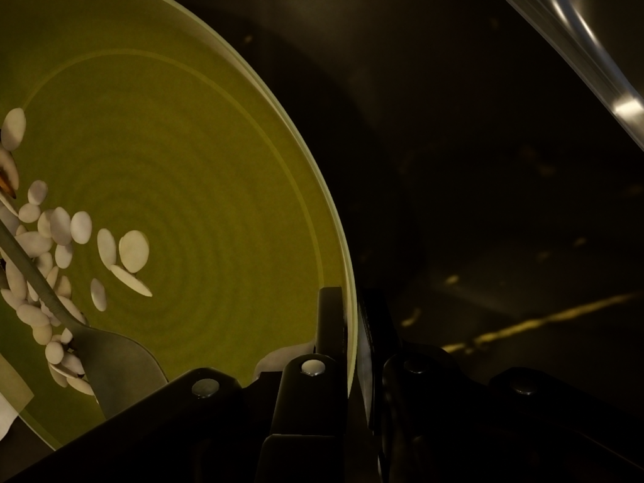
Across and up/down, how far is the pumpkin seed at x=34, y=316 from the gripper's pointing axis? Left by 132 millimeters and down by 28 millimeters.
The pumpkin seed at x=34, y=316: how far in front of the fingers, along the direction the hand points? 54 millimeters.
